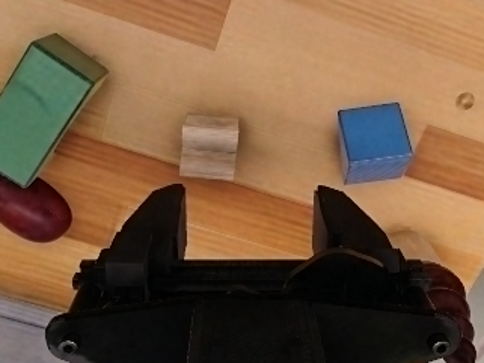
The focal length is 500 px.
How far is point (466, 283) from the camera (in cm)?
27.3
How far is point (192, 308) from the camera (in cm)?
11.9
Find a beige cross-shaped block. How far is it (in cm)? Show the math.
Pixel: (214, 140)
Edges: (206, 177), (211, 114)
Size in pixels = sqrt((211 - 206)^2 + (177 - 114)^2) = 63 px
Physical size: about 3.0 cm
Depth = focal length * physical size / size in pixels = 500 * 3.0 / 63 = 23.8 cm
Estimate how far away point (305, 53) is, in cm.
23.0
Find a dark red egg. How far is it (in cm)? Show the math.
Pixel: (17, 208)
Edges: (7, 228), (43, 180)
Size in pixels = sqrt((43 - 7)^2 + (228 - 180)^2) = 60 px
Physical size: about 2.9 cm
Depth = focal length * physical size / size in pixels = 500 * 2.9 / 60 = 24.2 cm
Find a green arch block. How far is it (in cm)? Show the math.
Pixel: (70, 71)
Edges: (3, 87), (67, 129)
Size in pixels = sqrt((67 - 3)^2 + (129 - 87)^2) = 77 px
Physical size: about 3.0 cm
Depth = focal length * physical size / size in pixels = 500 * 3.0 / 77 = 19.5 cm
